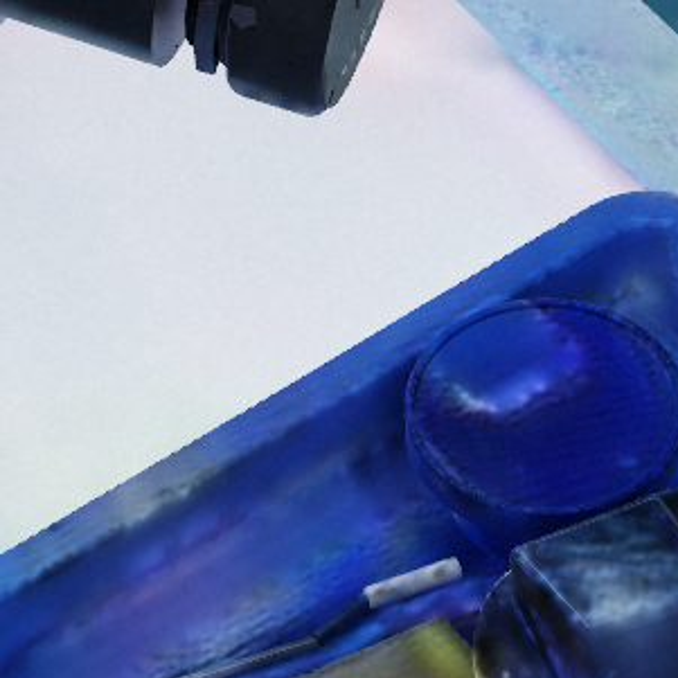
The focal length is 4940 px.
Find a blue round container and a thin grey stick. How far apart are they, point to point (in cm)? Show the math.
Blue round container: pixel (507, 420), depth: about 117.2 cm
Thin grey stick: pixel (332, 629), depth: about 117.1 cm
Gap in the image plane: about 6.5 cm
Depth gap = 117.2 - 117.1 = 0.1 cm
Straight-line distance = sqrt(gap in the image plane^2 + depth gap^2) = sqrt(6.5^2 + 0.1^2) = 6.5 cm
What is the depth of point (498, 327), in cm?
119.0
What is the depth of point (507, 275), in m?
1.211
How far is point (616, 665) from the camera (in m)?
1.101
